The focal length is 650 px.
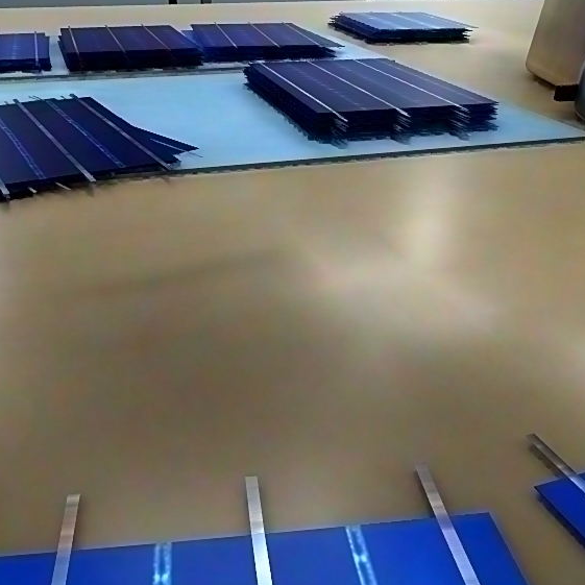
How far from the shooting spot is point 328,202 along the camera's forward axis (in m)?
0.287

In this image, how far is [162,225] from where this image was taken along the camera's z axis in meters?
0.260

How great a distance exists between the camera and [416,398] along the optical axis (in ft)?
0.533

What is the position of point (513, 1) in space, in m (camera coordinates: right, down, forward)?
(0.369, -0.482, 1.173)

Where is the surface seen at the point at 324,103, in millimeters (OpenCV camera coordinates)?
(17, -104, 382)

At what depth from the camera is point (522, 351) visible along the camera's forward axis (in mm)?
184

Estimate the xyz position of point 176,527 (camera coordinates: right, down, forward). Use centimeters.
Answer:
(-2.3, 4.6, 12.2)

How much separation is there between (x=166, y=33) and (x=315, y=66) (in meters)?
0.215

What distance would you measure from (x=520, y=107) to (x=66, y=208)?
30.7 centimetres

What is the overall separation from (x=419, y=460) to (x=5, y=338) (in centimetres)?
12.0

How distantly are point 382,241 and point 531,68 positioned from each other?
36.9 cm

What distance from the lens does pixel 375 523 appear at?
0.123 m

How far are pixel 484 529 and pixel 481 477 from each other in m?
0.017

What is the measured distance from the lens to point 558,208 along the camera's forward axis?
287mm

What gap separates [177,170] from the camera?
0.315 metres

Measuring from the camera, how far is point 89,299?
20.4cm

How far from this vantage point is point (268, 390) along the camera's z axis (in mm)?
164
